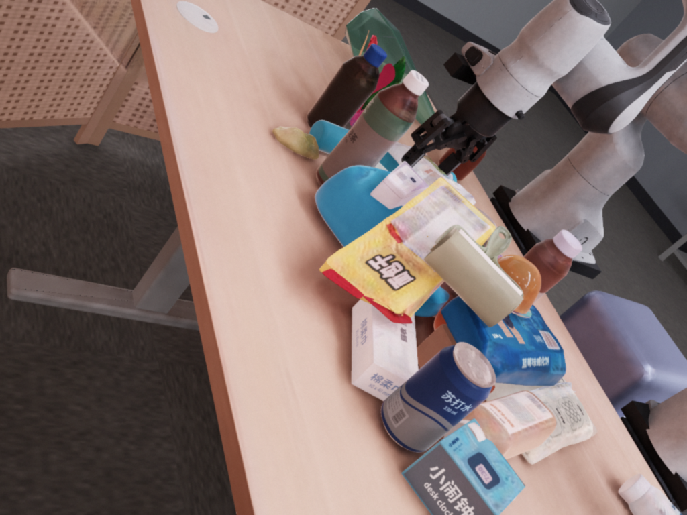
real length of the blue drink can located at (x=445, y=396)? 12.7 cm
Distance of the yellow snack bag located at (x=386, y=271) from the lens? 84.6 cm
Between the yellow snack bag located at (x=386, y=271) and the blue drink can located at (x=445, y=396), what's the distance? 17.5 cm
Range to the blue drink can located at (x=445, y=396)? 72.8 cm
